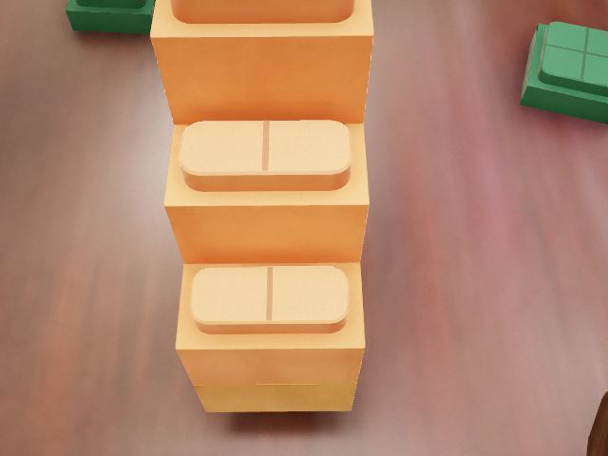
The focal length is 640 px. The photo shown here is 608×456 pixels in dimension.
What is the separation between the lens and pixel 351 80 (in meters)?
0.10

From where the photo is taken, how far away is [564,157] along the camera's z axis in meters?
0.21

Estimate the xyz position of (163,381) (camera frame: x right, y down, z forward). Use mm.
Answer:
(-37, 41, 170)

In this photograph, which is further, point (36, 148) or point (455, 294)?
point (36, 148)

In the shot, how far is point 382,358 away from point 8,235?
117 mm

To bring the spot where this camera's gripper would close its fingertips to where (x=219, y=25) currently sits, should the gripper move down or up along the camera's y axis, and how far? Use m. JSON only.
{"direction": "up", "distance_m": 0.058}

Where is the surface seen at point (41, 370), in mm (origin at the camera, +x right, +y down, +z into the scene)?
(-70, 38, 172)

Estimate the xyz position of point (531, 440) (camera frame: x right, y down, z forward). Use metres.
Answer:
(0.057, 0.054, 0.162)

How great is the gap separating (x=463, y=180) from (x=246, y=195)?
12.1 cm

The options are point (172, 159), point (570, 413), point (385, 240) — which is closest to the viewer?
point (172, 159)

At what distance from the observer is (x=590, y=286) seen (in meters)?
0.18

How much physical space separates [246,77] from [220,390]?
6.2cm

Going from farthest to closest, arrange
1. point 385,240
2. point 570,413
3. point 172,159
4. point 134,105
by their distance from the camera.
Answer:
point 134,105 → point 385,240 → point 570,413 → point 172,159

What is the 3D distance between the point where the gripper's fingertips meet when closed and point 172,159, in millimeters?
43

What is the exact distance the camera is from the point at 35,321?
179 millimetres

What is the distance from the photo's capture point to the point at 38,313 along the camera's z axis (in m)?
0.18

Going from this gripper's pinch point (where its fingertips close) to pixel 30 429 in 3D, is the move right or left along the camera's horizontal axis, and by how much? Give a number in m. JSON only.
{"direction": "left", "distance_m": 0.063}

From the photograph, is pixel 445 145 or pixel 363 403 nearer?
pixel 363 403

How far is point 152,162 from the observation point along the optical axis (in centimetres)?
20.8

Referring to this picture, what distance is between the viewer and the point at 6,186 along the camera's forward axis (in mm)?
203

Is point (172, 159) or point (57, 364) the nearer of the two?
point (172, 159)

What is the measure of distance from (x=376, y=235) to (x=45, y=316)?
9.8 centimetres

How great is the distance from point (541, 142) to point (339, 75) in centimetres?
13.7

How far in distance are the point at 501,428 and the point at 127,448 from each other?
0.10 metres

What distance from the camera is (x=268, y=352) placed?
107 mm

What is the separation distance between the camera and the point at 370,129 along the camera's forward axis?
215 millimetres

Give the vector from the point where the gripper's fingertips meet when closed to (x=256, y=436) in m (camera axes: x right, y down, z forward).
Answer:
(-0.006, 0.024, 0.069)
